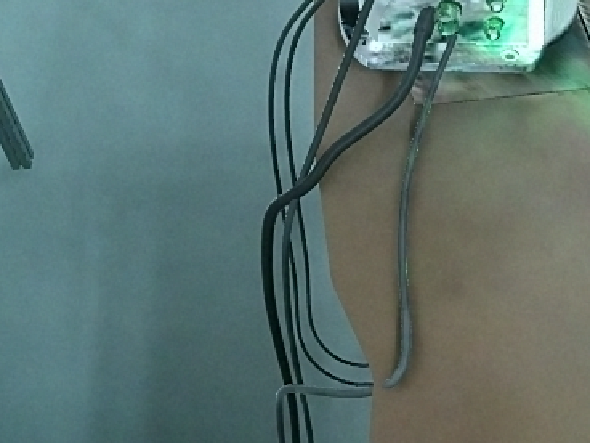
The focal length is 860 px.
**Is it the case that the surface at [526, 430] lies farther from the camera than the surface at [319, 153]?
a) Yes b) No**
b

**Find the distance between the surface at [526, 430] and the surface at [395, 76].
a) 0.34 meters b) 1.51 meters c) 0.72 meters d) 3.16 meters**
a

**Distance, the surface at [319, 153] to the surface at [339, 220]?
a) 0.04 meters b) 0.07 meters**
b

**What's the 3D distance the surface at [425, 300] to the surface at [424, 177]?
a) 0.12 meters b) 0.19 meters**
a

